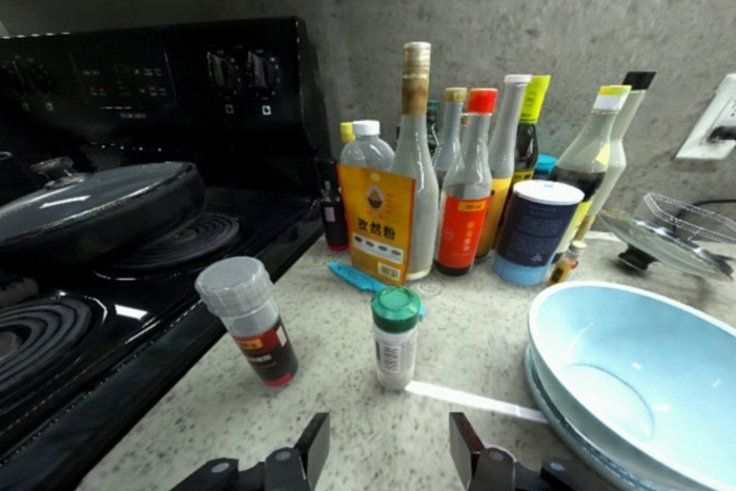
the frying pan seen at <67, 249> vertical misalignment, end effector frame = Up: 13.0 cm
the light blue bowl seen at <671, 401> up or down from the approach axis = Down
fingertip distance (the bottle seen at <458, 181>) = 28.9 cm
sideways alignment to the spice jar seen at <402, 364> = Right: 1.1 cm
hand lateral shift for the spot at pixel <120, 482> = Left: 22.0 cm
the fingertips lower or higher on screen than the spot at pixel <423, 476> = Higher
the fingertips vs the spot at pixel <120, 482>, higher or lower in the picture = Higher
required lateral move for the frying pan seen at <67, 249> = Left
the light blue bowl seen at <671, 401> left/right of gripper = Right
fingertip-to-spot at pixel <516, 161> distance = 40.1 cm
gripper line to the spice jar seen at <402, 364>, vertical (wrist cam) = Up: 1.4 cm
